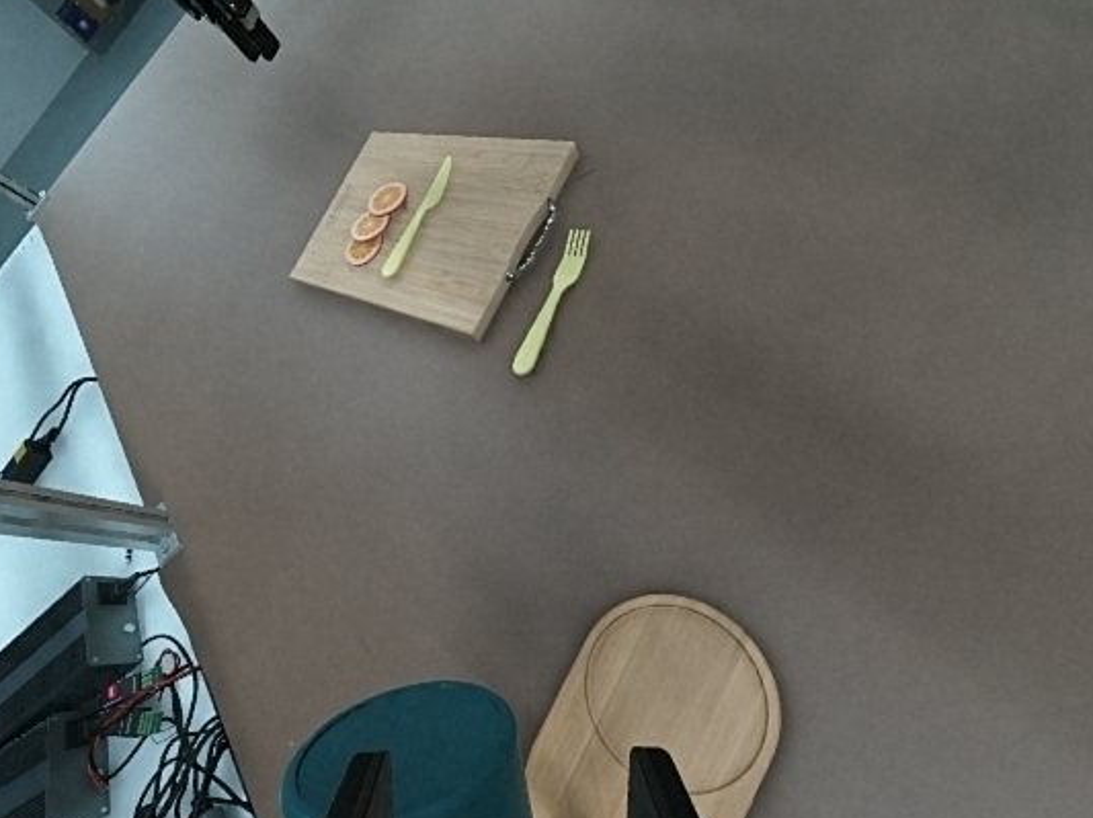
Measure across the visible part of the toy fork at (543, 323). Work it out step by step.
Physical size ~ 15.8 cm
Edge pixels: (521, 374), (584, 230)
Size in the image = sqrt((584 - 521)**2 + (374 - 230)**2) = 157 px
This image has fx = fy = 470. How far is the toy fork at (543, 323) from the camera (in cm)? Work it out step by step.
Depth = focal length * physical size / size in the image = 470 * 15.8 / 157 = 47.3 cm
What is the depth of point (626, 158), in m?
0.48
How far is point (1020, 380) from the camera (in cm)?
30.6
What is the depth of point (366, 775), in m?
0.07
